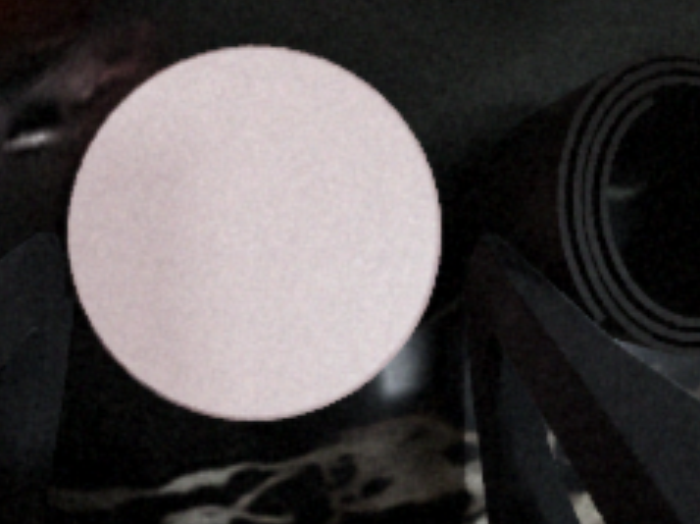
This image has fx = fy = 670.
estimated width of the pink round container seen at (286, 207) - 50 millimetres
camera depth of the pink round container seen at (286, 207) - 87 millimetres
